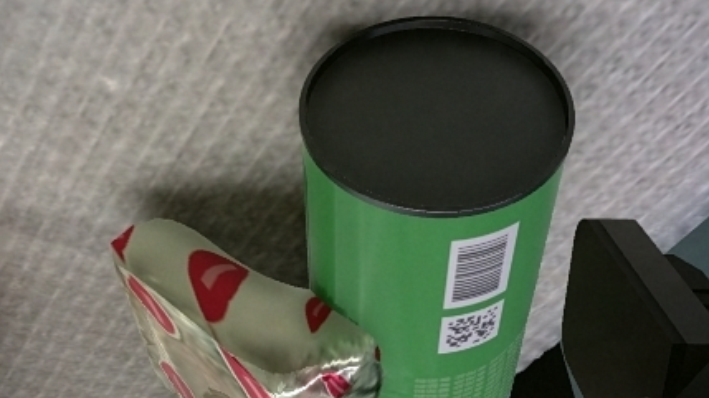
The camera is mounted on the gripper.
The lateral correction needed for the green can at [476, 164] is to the right.
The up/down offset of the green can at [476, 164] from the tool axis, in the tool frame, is 2.4 cm down.
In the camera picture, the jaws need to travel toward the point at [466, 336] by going down.
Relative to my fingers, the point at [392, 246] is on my right.
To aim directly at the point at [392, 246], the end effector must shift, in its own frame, down.
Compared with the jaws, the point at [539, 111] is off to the right.
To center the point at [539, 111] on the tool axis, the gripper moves 6.9 cm right and 1.6 cm down.
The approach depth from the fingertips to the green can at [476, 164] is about 10.4 cm.
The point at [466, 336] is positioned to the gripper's right.
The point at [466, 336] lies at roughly 29.5 cm from the camera.
